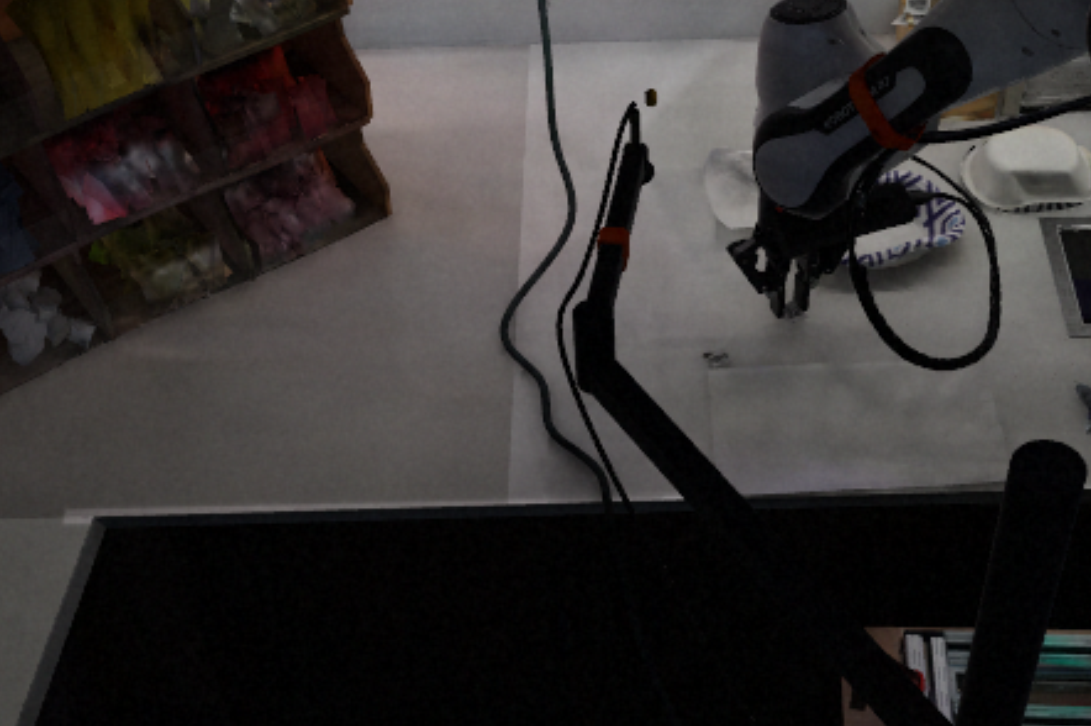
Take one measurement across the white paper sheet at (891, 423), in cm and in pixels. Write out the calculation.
Physical size ≈ 27.9 cm
Opposite edges: (713, 432), (999, 419)
Apparent size = √((999 - 713)² + (432 - 419)²) = 286 px
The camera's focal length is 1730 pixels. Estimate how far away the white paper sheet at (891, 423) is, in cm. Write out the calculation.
Depth = focal length · physical size / apparent size = 1730 · 27.9 / 286 = 168.8 cm
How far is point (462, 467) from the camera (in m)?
1.68
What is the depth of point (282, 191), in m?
1.90
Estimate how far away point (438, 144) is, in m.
2.03
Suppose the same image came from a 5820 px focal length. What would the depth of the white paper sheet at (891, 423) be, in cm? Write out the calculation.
Depth = focal length · physical size / apparent size = 5820 · 27.9 / 286 = 567.8 cm
